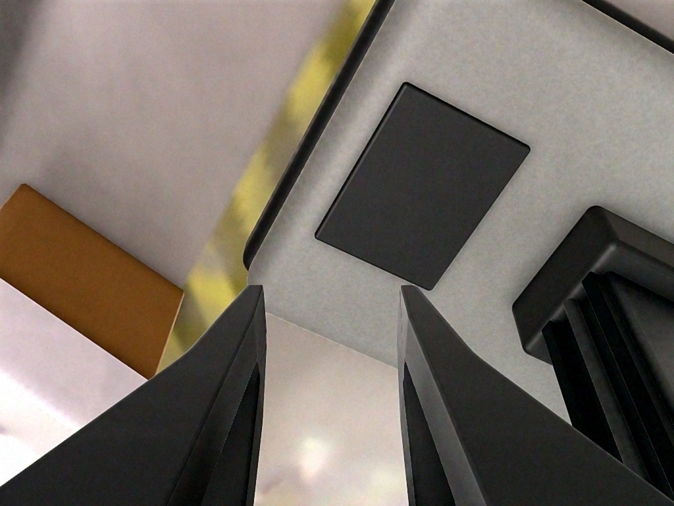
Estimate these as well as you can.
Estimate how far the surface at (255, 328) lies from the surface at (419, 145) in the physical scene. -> Roughly 67.8 centimeters in a straight line.
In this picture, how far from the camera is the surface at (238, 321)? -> It's 12.5 centimeters away.
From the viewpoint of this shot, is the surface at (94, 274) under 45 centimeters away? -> no
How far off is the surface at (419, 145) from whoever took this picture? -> Roughly 79.0 centimeters.
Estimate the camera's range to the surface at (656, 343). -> 67.9 centimeters from the camera.
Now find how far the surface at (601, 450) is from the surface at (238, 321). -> I get 6.0 centimeters.
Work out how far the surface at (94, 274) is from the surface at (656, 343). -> Approximately 69.2 centimeters.
